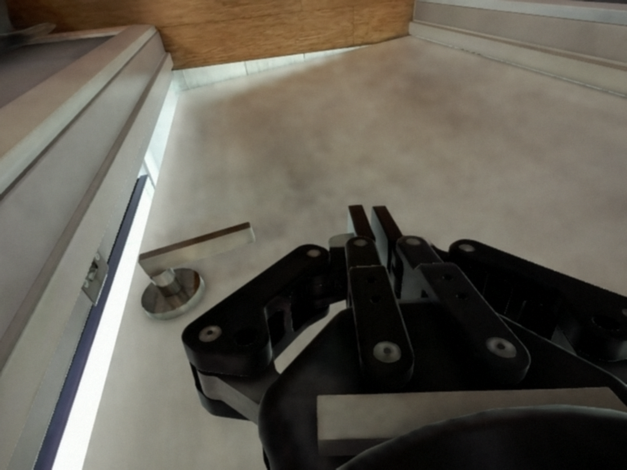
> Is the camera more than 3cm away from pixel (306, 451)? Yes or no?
Yes.
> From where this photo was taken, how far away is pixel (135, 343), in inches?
Approximately 13.4in.
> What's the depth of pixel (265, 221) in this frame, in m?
Pixel (265, 221) sits about 0.465m away.
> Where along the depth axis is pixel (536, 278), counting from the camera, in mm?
It's about 104mm away.
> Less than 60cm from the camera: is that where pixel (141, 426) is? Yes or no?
Yes.
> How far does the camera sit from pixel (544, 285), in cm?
10.2cm from the camera.
